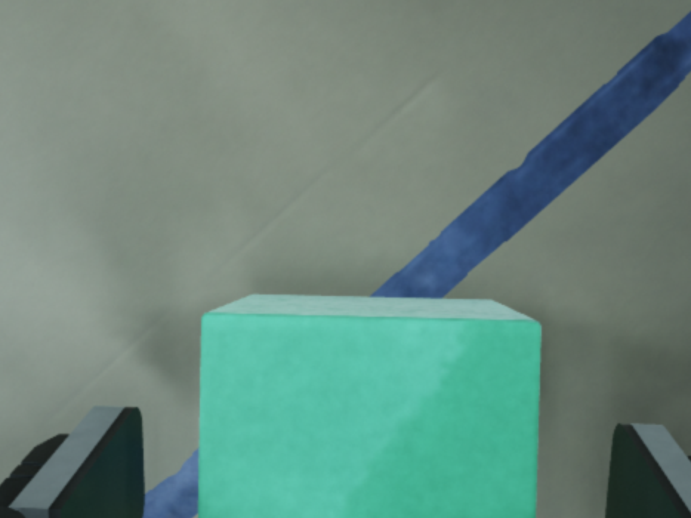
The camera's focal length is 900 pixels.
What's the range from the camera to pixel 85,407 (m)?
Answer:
0.177 meters.
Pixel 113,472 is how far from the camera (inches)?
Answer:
5.3 inches.
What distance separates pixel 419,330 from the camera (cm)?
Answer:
12.5 centimeters.
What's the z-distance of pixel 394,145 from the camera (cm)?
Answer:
17.5 centimeters.
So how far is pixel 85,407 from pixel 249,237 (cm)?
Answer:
4.7 centimeters.
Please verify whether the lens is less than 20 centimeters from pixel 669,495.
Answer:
Yes.
